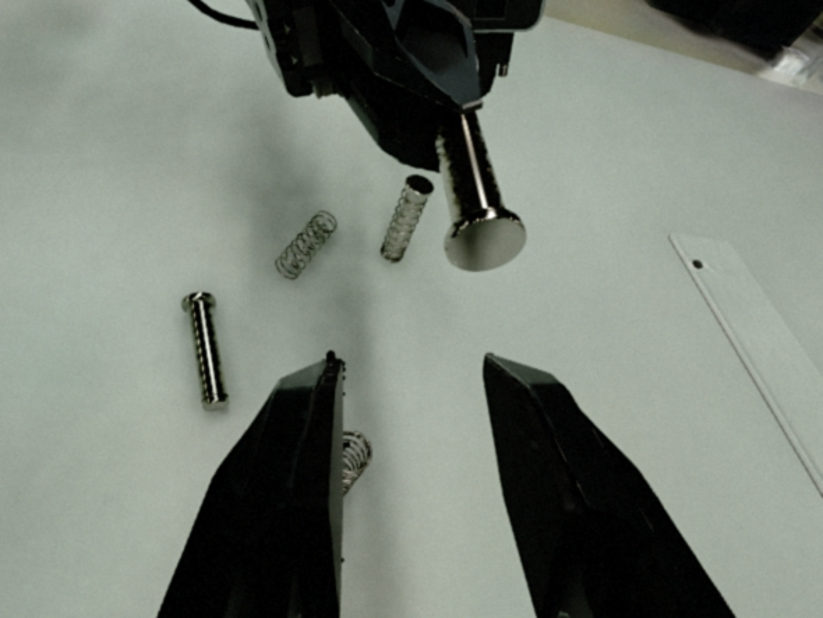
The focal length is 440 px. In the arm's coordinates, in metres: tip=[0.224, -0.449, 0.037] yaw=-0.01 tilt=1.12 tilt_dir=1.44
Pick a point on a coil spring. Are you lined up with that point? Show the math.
Coil spring: at (349, 477)
Spot straight below the gripper: (330, 486)
Gap right in the image: about -0.001 m
Gap up in the image: about -0.008 m (as if seen from straight overhead; perspective puts the point's pixel above the landing spot)
Image right, in the arm's axes = (cos(yaw), sin(yaw)) = (cos(-0.01), sin(-0.01)) = (1.000, -0.010)
Image up, in the arm's axes = (-sin(yaw), cos(yaw)) = (0.010, 1.000)
Move = gap right * image right + gap up * image up = -0.001 * (1.000, -0.010) + (-0.008) * (0.010, 1.000) = (-0.001, -0.008) m
Target = tip + move = (0.224, -0.449) + (-0.001, -0.008) = (0.223, -0.457) m
Distance to move = sqrt((-0.001)^2 + (-0.008)^2) = 0.008 m
Lined up (within 0.02 m)? 0.008 < 0.02, so yes
